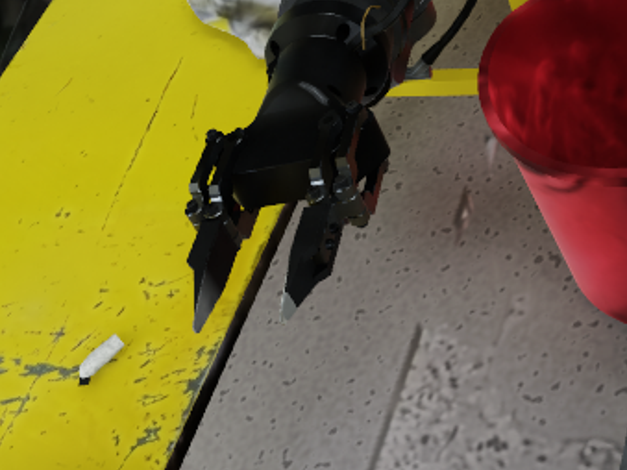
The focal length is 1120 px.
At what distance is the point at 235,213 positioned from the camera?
0.549 meters

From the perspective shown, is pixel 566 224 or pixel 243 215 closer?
pixel 243 215

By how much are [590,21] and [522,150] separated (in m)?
0.253

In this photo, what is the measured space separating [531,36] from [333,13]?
0.688 meters

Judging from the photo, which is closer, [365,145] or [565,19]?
[365,145]

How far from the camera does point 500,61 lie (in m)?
1.194

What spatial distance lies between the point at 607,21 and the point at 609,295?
0.303m

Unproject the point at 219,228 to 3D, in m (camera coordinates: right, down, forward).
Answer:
(-0.044, -0.003, 0.520)

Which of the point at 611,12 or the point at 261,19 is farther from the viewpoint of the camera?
the point at 611,12

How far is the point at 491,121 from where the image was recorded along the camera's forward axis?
111.7 centimetres

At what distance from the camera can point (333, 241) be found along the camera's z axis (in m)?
0.496

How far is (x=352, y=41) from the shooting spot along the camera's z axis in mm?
580

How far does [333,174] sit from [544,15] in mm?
761

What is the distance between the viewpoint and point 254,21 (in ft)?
2.947

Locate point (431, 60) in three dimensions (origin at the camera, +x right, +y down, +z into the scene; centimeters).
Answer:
(7.2, -10.7, 68.7)

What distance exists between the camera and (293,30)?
1.936 ft

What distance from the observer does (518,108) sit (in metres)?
1.233
